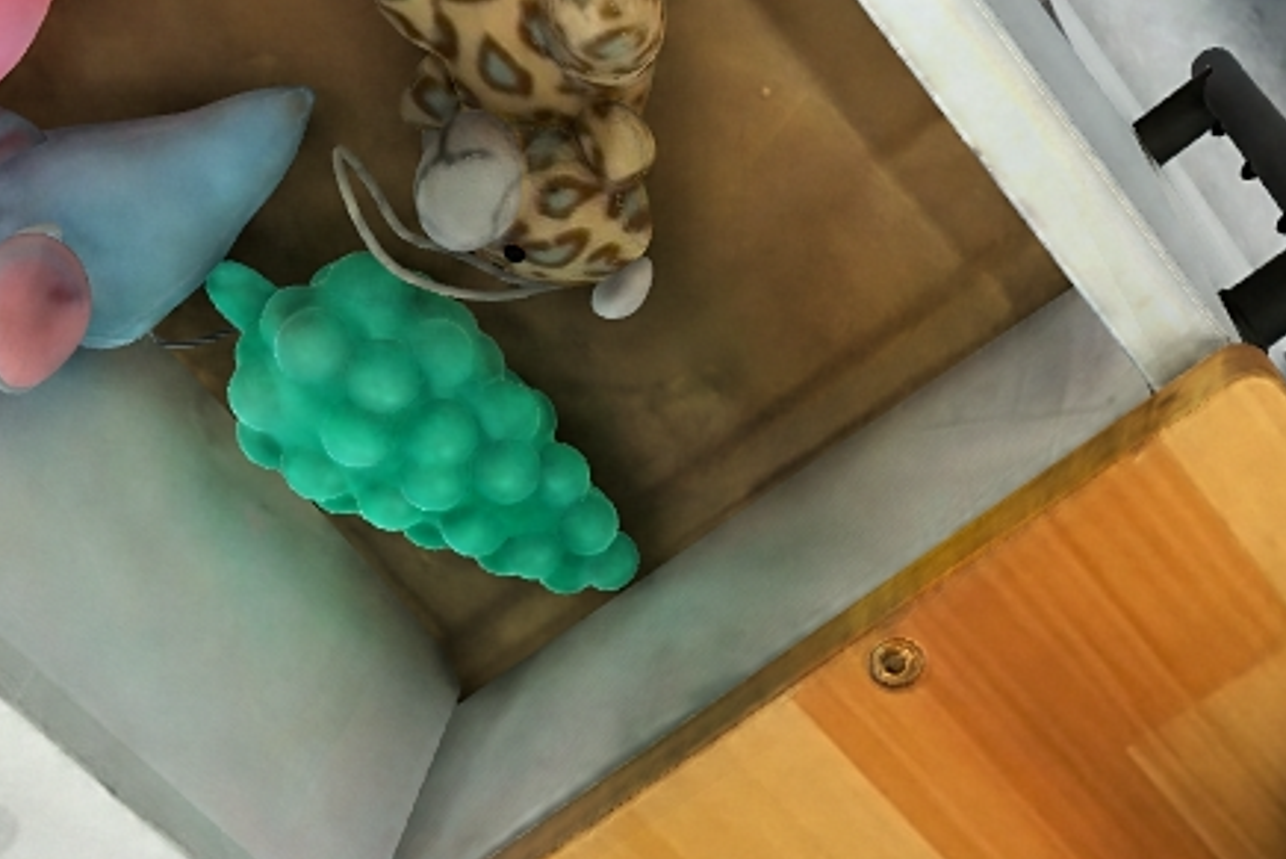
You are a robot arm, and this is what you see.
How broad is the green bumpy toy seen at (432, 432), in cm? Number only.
3.8
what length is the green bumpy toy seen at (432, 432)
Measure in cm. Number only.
8.2
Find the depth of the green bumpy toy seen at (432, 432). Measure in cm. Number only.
29.4
